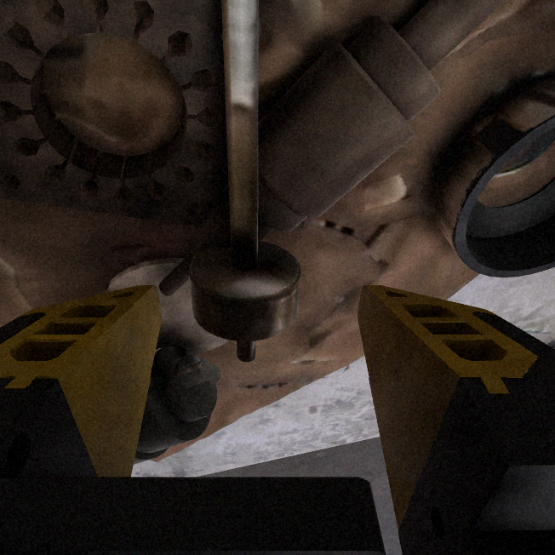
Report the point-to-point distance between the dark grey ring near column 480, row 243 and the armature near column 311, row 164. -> about 0.103 m
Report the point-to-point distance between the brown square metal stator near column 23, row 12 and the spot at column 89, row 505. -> about 0.105 m
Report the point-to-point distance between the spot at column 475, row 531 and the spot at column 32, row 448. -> about 0.074 m
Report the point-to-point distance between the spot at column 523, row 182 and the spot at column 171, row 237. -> about 0.146 m
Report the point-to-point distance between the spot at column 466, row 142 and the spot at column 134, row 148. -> about 0.113 m
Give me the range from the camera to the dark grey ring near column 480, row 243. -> about 0.184 m
